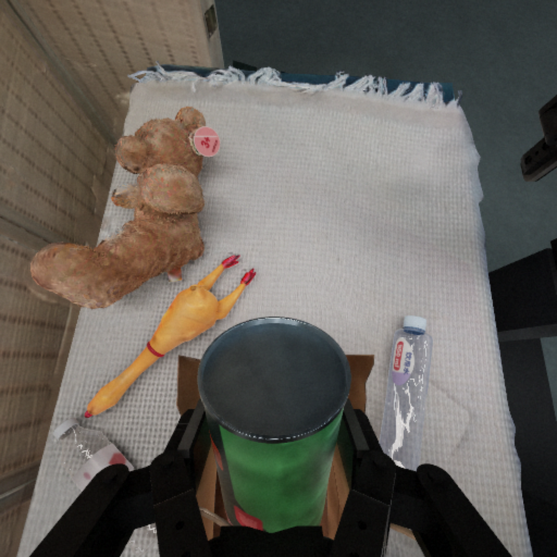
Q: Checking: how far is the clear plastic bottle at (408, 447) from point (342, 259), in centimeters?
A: 30.4 centimeters
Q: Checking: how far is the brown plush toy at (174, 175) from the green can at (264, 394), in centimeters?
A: 33.6 centimeters
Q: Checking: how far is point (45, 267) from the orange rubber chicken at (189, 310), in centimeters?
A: 18.2 centimeters
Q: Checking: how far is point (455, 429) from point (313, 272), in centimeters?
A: 33.3 centimeters
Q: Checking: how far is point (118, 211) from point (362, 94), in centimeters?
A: 57.6 centimeters
